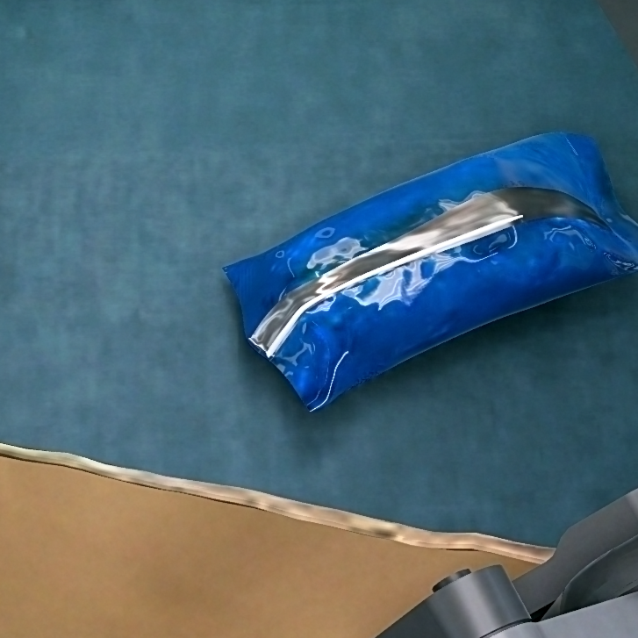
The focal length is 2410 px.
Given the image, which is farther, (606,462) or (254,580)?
(606,462)

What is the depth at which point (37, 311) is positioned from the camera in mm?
667

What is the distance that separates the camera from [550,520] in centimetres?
63.4

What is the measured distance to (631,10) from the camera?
27.9 centimetres

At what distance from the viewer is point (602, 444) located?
647 millimetres

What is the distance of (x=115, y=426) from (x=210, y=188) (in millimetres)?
83

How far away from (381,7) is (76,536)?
291 millimetres

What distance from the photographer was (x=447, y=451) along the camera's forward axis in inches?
25.38

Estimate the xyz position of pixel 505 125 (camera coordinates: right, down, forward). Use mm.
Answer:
(55, -56, 705)

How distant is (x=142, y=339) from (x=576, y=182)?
0.419 feet

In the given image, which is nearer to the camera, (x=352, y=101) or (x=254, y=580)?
(x=254, y=580)

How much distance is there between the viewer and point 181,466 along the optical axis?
641 mm

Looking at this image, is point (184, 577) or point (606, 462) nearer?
point (184, 577)

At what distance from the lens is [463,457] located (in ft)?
2.112

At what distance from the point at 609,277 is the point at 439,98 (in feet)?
0.304

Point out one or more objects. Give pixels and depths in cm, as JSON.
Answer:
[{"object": "blue snack pack", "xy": [554, 187], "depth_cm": 65.2}]

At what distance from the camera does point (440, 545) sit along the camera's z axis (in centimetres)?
45.4

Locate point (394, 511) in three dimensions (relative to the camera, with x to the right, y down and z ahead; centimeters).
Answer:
(2.0, 5.1, 63.5)
